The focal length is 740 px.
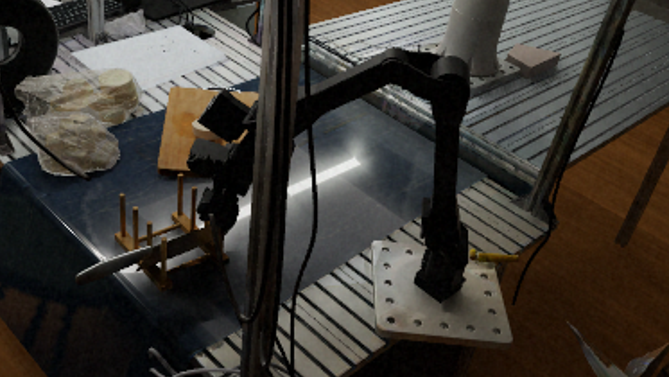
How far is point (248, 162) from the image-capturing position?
1154 mm

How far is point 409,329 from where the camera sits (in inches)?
46.95

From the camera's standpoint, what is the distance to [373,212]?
1459 millimetres

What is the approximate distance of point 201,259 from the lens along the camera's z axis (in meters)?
1.26

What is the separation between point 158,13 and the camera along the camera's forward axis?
6.692ft

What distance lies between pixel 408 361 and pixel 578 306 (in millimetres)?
1108

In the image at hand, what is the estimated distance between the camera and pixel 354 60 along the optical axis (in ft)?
6.12

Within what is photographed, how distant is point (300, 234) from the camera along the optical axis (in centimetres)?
137.3

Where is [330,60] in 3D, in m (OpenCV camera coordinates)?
(-0.009, -0.327, 1.890)

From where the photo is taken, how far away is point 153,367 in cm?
116.5

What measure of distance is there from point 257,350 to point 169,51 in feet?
3.64

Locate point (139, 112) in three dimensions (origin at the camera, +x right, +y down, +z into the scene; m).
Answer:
(-0.433, -0.169, 1.640)

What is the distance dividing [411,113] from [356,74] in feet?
2.31

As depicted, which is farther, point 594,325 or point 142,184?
point 594,325

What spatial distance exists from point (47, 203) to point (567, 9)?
1762 mm

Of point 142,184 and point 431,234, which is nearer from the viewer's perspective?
point 431,234

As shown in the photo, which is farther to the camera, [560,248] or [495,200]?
[560,248]
